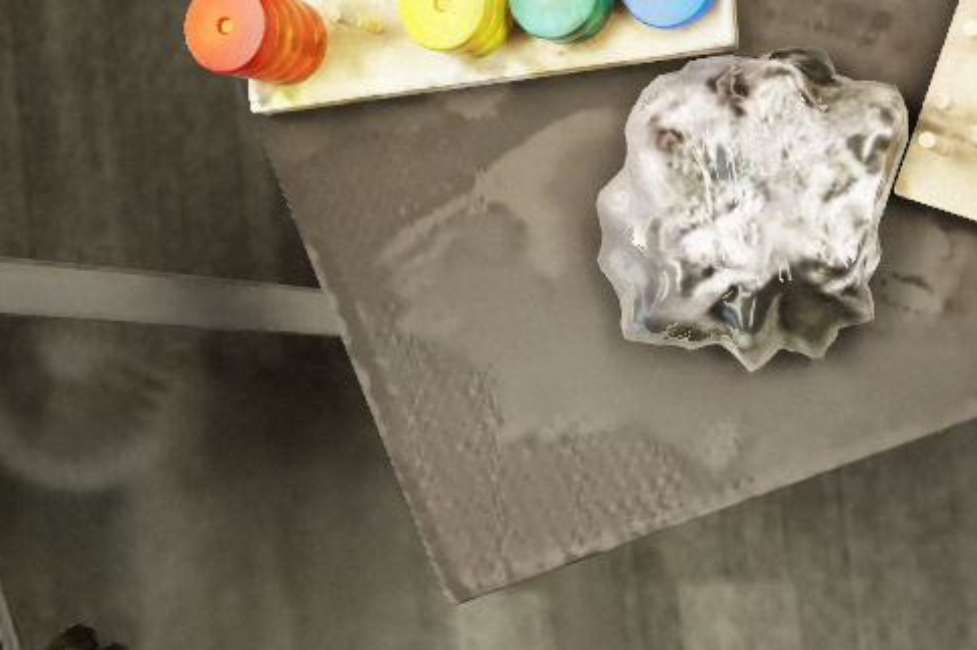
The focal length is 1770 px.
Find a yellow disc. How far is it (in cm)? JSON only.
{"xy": [451, 37], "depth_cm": 66.8}
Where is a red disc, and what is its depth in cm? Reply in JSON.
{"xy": [233, 47], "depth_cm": 67.8}
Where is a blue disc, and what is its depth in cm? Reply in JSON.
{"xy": [693, 1], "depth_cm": 65.5}
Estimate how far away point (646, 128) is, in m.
0.645
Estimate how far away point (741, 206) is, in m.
0.624
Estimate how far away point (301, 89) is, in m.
0.725
